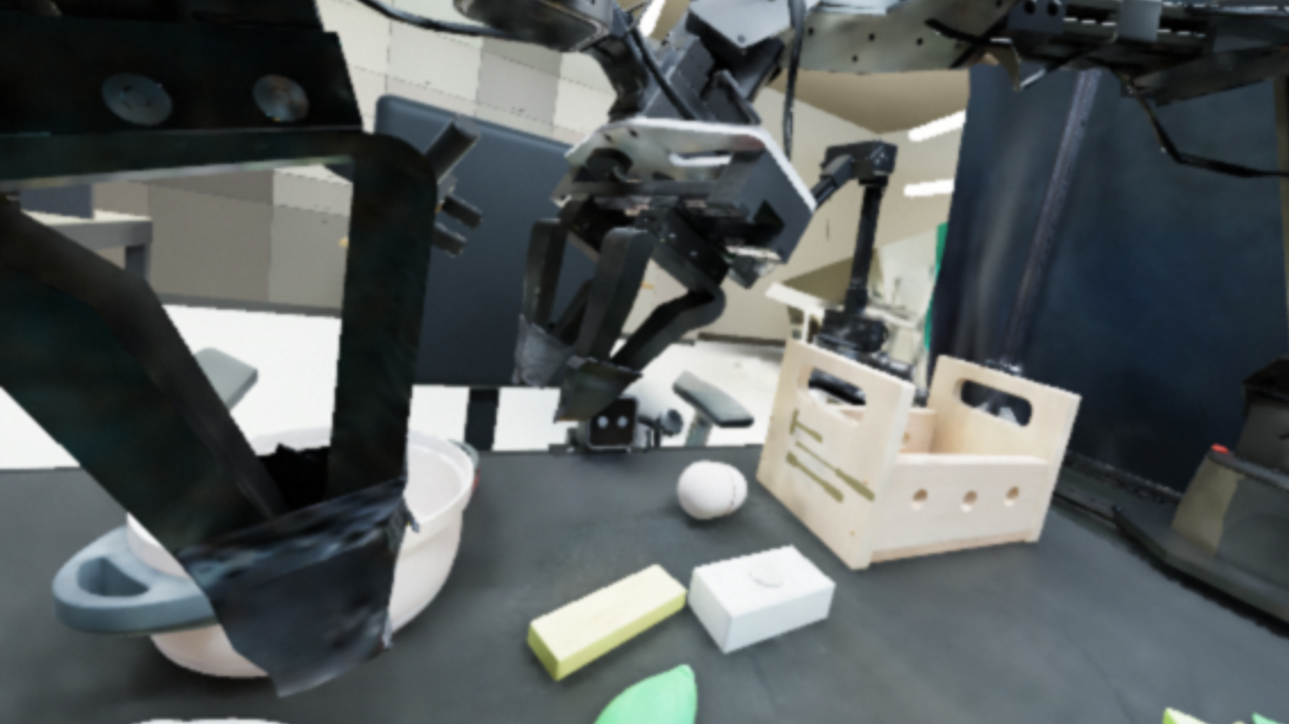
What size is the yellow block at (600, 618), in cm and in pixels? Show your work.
True size ≈ 7.5 cm
Opposite edges: (537, 655), (671, 577)
Apparent size = √((671 - 537)² + (655 - 577)²) = 155 px
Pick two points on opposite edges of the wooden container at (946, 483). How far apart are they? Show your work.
True size ≈ 23.3 cm
Opposite edges: (767, 432), (1051, 496)
Apparent size = √((1051 - 767)² + (496 - 432)²) = 291 px
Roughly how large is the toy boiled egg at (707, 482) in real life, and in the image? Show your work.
True size ≈ 3.8 cm
Opposite edges: (707, 462), (707, 519)
Apparent size = 519 - 462 = 57 px
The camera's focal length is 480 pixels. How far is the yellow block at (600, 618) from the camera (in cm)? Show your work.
Distance = focal length · true size / apparent size = 480 · 7.5 / 155 = 23.2 cm
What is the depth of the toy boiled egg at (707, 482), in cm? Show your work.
Distance = focal length · true size / apparent size = 480 · 3.8 / 57 = 32.0 cm
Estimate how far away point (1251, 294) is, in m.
0.54
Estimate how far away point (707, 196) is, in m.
0.16
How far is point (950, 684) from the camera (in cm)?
23.6
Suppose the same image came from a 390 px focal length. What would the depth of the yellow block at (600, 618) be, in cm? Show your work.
Distance = focal length · true size / apparent size = 390 · 7.5 / 155 = 18.9 cm
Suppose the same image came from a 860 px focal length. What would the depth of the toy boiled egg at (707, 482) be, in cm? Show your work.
Distance = focal length · true size / apparent size = 860 · 3.8 / 57 = 57.3 cm
